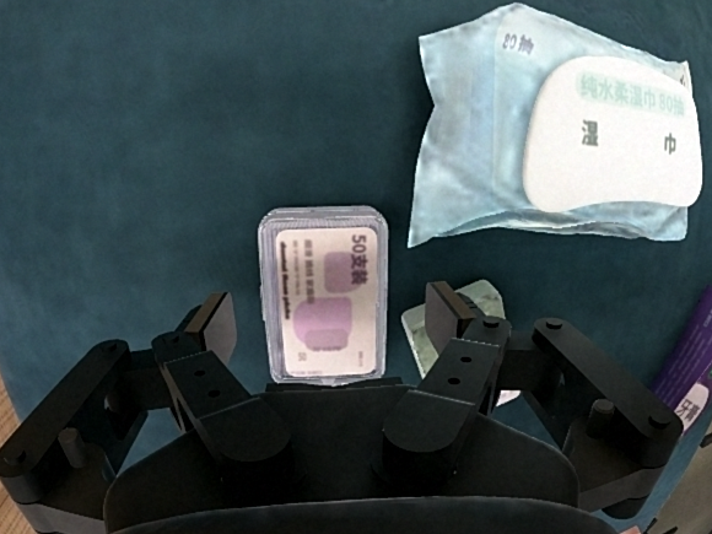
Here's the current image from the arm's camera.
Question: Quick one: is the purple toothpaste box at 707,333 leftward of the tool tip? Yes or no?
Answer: no

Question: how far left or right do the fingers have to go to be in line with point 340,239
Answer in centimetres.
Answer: 0.5 cm right

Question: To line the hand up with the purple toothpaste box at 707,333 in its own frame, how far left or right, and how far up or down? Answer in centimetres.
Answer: 29.4 cm right, then 5.9 cm down

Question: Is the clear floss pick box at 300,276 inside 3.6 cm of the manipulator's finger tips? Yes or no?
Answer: yes

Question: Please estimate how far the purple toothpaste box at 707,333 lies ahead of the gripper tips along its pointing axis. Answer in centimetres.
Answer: roughly 2.8 cm

